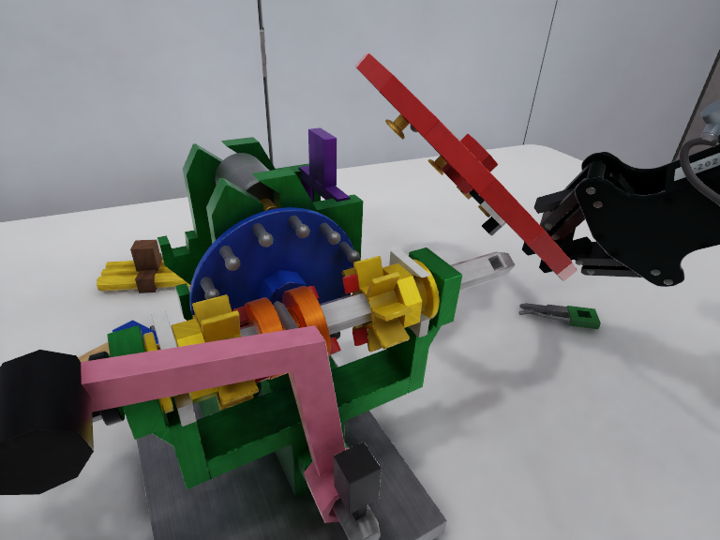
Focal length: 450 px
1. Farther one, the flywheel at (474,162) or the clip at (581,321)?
The clip
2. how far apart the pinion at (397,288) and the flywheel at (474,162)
6.7 cm
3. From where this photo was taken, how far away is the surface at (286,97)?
50.7 cm
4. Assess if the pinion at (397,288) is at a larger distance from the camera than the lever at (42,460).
Yes
